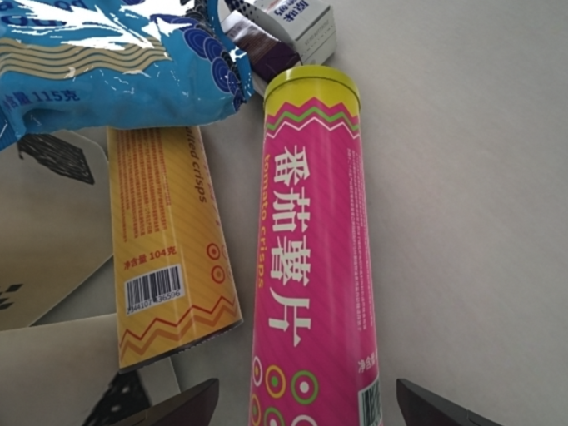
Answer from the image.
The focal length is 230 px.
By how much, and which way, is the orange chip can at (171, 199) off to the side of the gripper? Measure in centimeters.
8.8cm left.

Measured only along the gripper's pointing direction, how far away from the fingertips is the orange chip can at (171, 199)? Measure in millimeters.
26mm.

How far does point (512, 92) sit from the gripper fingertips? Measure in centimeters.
23.7cm.

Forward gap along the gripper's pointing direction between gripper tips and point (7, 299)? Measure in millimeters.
55mm.

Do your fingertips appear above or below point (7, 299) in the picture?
Below.

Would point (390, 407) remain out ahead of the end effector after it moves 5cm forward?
No.

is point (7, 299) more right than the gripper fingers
No.

